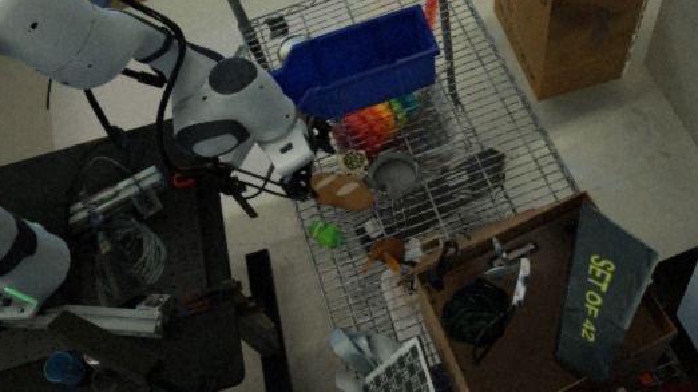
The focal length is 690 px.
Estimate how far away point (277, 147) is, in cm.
110.3
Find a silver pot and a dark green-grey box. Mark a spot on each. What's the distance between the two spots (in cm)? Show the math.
Silver pot: at (401, 169), depth: about 140.4 cm
Dark green-grey box: at (598, 277), depth: about 98.5 cm
Offset across the image: about 30.7 cm
Depth offset = 140.4 - 98.5 = 41.9 cm
Straight-line distance = sqrt(offset across the image^2 + depth offset^2) = sqrt(30.7^2 + 41.9^2) = 51.9 cm
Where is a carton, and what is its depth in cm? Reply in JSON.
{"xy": [540, 2], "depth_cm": 195.7}
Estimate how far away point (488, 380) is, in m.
1.011
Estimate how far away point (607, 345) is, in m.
0.919
